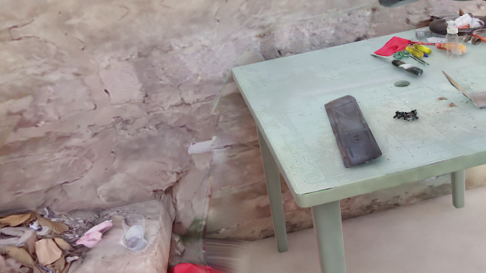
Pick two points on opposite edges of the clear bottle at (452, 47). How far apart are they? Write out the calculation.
Actual span ≈ 8.9 cm
Edges: (451, 31), (453, 61)
Apparent span = sqrt((453 - 451)^2 + (61 - 31)^2) = 30 px
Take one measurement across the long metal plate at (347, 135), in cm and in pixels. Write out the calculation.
Actual span ≈ 8.4 cm
Edges: (334, 136), (368, 125)
Apparent span = sqrt((368 - 334)^2 + (136 - 125)^2) = 36 px
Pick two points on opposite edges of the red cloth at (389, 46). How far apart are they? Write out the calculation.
Actual span ≈ 11.4 cm
Edges: (375, 51), (411, 40)
Apparent span = sqrt((411 - 375)^2 + (51 - 40)^2) = 38 px
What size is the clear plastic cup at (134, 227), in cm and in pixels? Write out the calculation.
Actual span ≈ 9.8 cm
Edges: (131, 214), (138, 245)
Apparent span = sqrt((138 - 131)^2 + (245 - 214)^2) = 32 px
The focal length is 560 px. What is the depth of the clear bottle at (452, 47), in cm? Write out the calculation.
Depth = focal length * actual span / apparent span = 560 * 8.9 / 30 = 166.1 cm
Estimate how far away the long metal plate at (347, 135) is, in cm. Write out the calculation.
Depth = focal length * actual span / apparent span = 560 * 8.4 / 36 = 130.7 cm
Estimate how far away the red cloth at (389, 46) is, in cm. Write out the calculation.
Depth = focal length * actual span / apparent span = 560 * 11.4 / 38 = 168.0 cm
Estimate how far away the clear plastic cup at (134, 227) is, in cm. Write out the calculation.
Depth = focal length * actual span / apparent span = 560 * 9.8 / 32 = 171.5 cm
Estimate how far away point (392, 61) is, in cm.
163.8
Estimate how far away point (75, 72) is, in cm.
178.7
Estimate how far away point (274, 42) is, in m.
1.871
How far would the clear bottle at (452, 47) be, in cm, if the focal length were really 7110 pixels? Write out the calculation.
Depth = focal length * actual span / apparent span = 7110 * 8.9 / 30 = 2109.3 cm
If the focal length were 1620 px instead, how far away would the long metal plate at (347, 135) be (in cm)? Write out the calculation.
Depth = focal length * actual span / apparent span = 1620 * 8.4 / 36 = 378.0 cm
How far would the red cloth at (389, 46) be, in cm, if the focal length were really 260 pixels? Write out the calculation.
Depth = focal length * actual span / apparent span = 260 * 11.4 / 38 = 78.0 cm
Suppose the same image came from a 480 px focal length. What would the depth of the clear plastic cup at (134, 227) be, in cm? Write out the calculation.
Depth = focal length * actual span / apparent span = 480 * 9.8 / 32 = 147.0 cm
